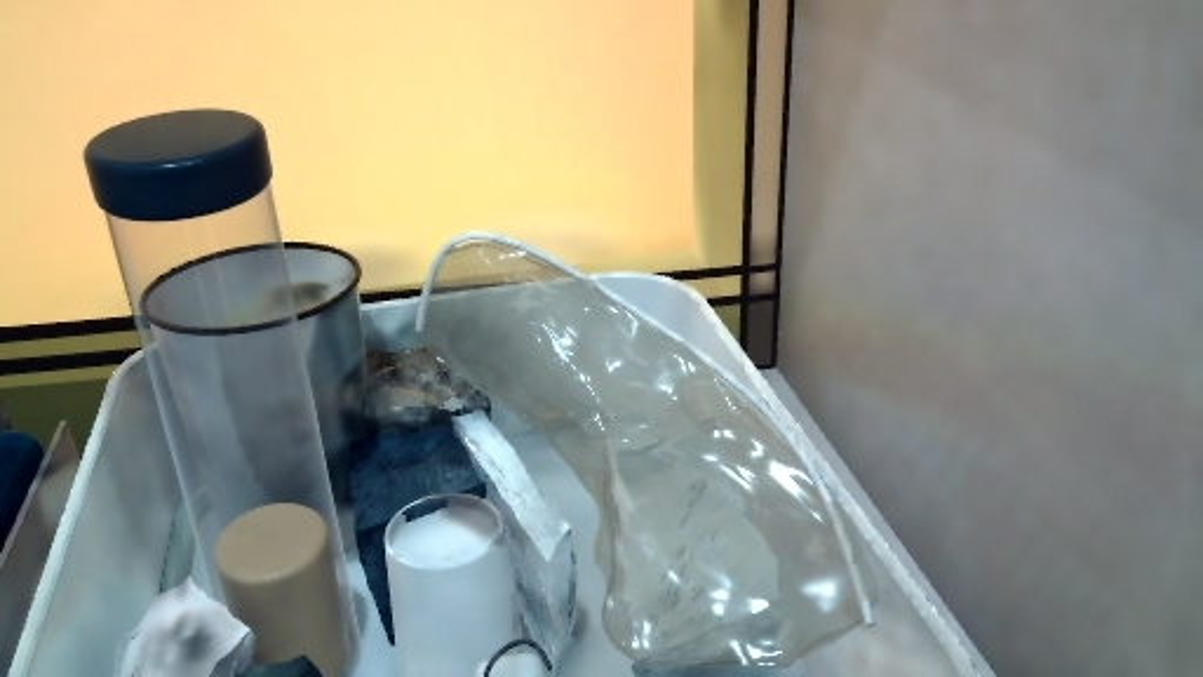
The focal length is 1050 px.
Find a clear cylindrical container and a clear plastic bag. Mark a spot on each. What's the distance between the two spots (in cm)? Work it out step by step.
Clear cylindrical container: pixel (226, 471), depth ≈ 32.4 cm
Clear plastic bag: pixel (710, 511), depth ≈ 32.7 cm
Offset in the image plane ≈ 15.0 cm
Depth offset = 32.7 − 32.4 = 0.3 cm
Total distance = √(offset in the image plane² + depth offset²) = √(15.0² + 0.3²) = 15.0 cm
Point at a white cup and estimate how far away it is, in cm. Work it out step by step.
Pixel: (428, 555)
Edge pixels: (390, 592), (511, 578)
Apparent size = √((511 − 390)² + (592 − 578)²) = 122 px
Actual size ≈ 4.2 cm
Depth = focal length × actual size ÷ apparent size = 1050 × 4.2 ÷ 122 = 36.1 cm
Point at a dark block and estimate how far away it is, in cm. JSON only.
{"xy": [412, 468], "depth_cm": 40.5}
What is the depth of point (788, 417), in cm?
38.6
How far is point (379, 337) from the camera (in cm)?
48.5
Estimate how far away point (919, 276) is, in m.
0.409
